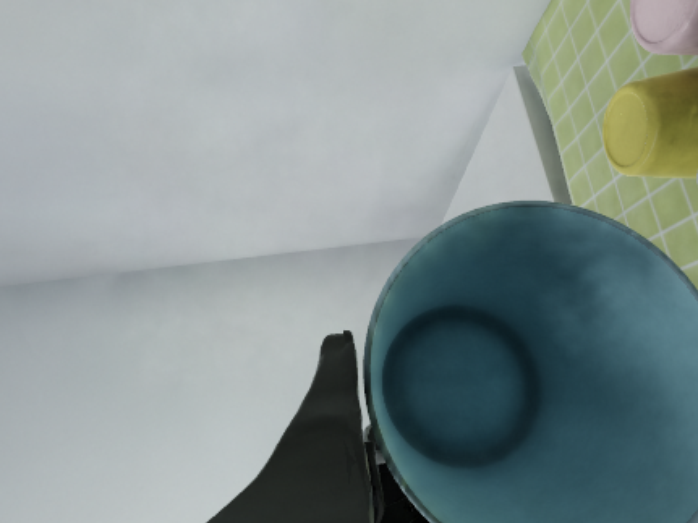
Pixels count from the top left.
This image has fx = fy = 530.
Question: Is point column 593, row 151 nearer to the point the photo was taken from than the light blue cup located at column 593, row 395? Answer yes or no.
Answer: no

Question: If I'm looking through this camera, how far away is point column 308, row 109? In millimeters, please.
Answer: ~863 mm

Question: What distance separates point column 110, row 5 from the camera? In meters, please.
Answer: ~0.579 m

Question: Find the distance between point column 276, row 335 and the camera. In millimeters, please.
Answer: ~1651 mm

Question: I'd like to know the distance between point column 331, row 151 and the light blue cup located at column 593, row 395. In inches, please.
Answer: ~36.1 in

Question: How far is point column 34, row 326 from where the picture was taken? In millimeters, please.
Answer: ~1642 mm

